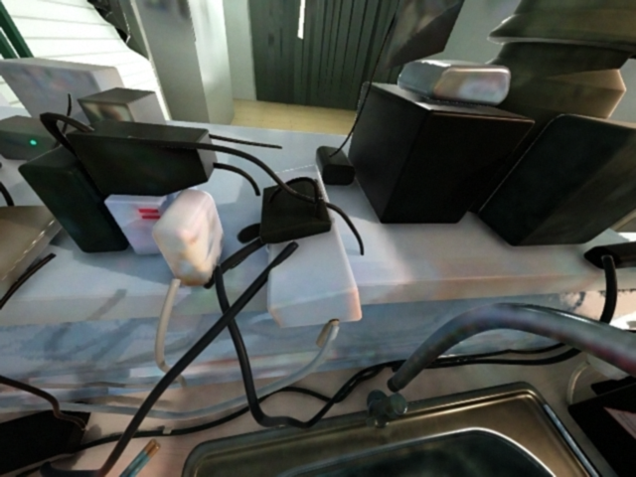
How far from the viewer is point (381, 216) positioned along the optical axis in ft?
0.91

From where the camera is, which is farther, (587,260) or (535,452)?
(535,452)

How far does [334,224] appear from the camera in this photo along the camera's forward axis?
0.620ft

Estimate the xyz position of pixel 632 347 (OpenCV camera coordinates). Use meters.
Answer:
(0.136, 0.047, 0.088)

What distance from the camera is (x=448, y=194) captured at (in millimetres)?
260

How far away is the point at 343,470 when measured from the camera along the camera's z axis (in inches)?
14.98

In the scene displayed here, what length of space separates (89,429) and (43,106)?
0.53 meters

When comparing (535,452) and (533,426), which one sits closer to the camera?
(535,452)

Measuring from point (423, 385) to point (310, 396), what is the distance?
0.20 m

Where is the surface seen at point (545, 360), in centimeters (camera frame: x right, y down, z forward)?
(32.0, 17.2, 28.8)

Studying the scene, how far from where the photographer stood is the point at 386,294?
0.728ft

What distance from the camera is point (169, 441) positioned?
277 mm

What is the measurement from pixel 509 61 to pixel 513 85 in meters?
0.04

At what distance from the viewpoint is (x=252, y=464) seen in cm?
27.1

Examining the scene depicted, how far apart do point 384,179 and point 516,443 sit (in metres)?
0.46

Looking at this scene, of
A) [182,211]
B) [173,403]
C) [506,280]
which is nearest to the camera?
[182,211]

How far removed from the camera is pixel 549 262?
0.863 feet
